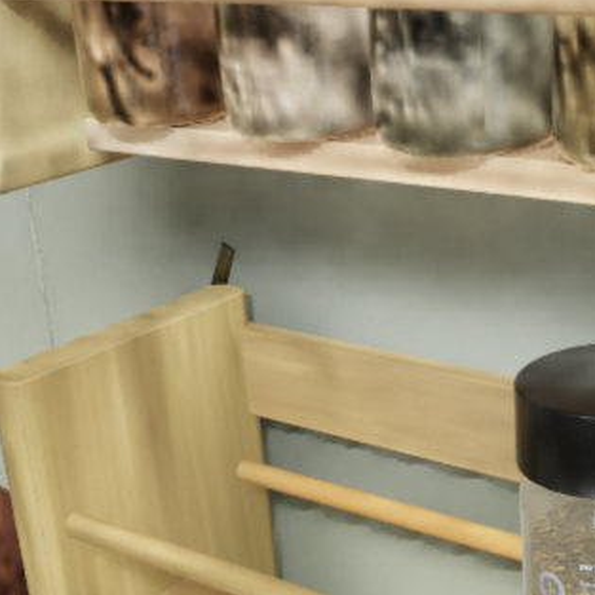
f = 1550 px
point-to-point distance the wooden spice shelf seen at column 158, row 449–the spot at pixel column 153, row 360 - 29 mm.
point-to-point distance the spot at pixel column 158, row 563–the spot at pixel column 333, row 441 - 92 mm.
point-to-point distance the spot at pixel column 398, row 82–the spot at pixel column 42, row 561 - 196 mm.
